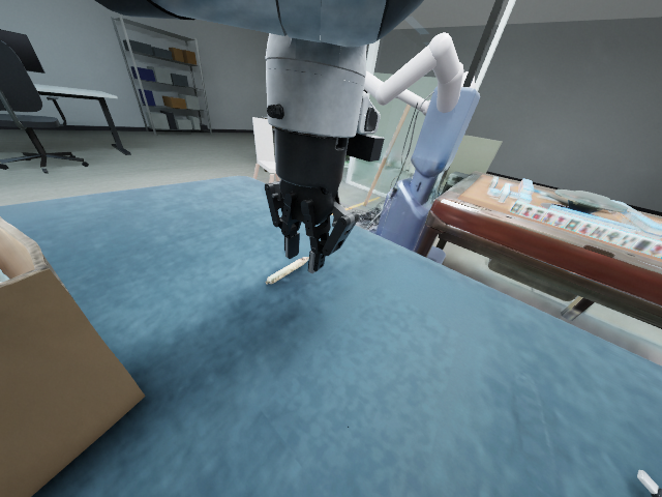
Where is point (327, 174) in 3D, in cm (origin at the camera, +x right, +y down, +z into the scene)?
(-0.4, -7.3, 20.7)

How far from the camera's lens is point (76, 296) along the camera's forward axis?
266mm

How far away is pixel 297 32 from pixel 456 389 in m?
0.336

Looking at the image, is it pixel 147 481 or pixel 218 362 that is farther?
pixel 218 362

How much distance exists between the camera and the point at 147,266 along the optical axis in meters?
0.324

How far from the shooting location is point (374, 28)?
0.100 m

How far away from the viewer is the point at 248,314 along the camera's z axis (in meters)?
0.278

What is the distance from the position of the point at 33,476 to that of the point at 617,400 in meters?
0.546

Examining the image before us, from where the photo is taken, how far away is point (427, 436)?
0.195m

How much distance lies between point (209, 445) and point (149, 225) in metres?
0.415

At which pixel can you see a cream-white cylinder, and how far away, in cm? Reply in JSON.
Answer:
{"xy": [300, 263], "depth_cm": 36.4}

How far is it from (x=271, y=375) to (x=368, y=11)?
28.1 centimetres

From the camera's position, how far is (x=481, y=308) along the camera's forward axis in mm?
347

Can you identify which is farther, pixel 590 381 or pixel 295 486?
pixel 590 381

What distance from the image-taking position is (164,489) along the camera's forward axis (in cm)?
15.0

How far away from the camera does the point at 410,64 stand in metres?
0.862

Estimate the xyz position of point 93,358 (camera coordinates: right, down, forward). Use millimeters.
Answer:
(-162, 75, 142)

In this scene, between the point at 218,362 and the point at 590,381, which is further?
the point at 590,381
